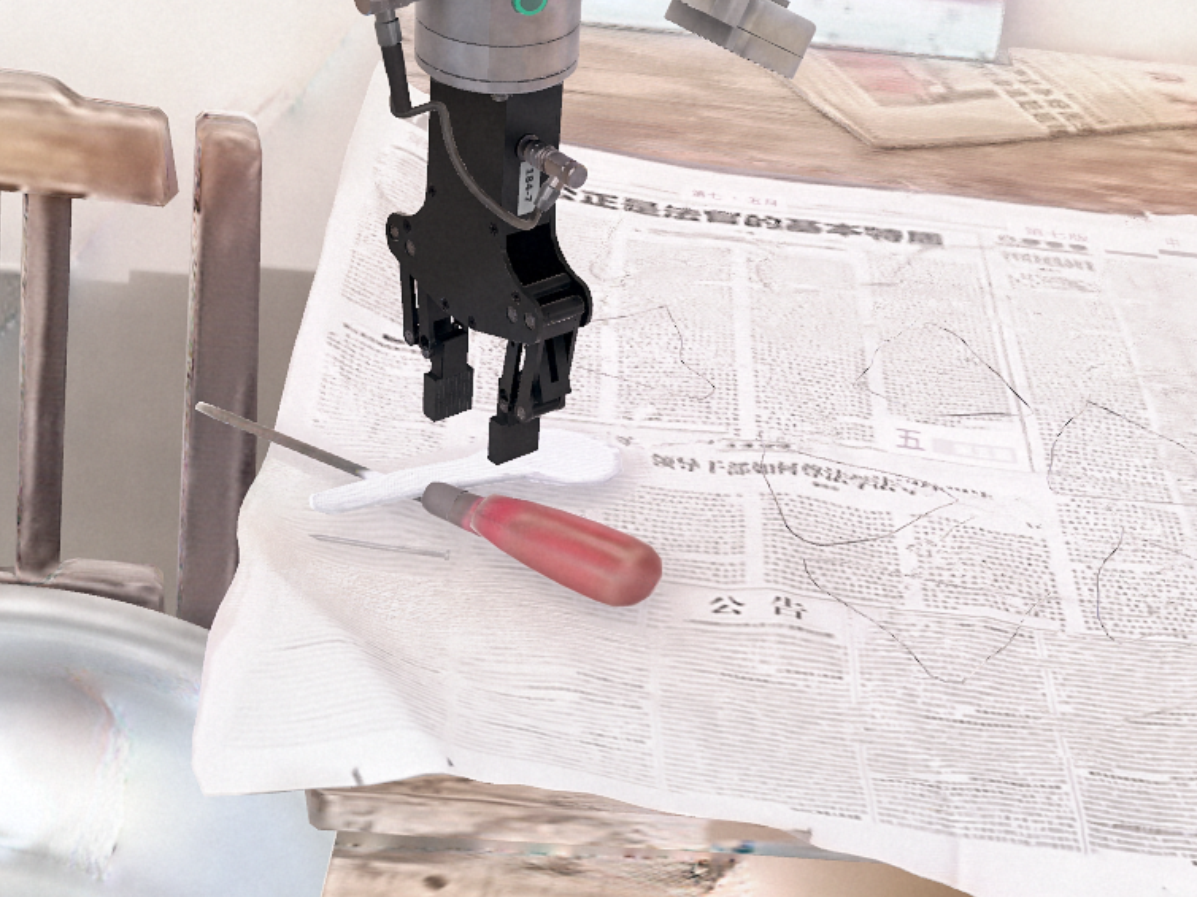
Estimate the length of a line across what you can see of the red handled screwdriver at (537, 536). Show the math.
Physical size: about 2.3 cm
Edge pixels: (526, 566), (550, 506)
Size in pixels = sqrt((550 - 526)^2 + (566 - 506)^2) = 65 px
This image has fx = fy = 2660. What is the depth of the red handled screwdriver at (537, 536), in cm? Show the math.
Distance from the camera = focal length * physical size / size in pixels = 2660 * 2.3 / 65 = 94.1 cm
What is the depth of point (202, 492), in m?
1.258
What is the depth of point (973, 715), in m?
0.927
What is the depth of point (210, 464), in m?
1.254
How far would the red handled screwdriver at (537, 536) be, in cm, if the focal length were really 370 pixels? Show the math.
Distance from the camera = focal length * physical size / size in pixels = 370 * 2.3 / 65 = 13.1 cm
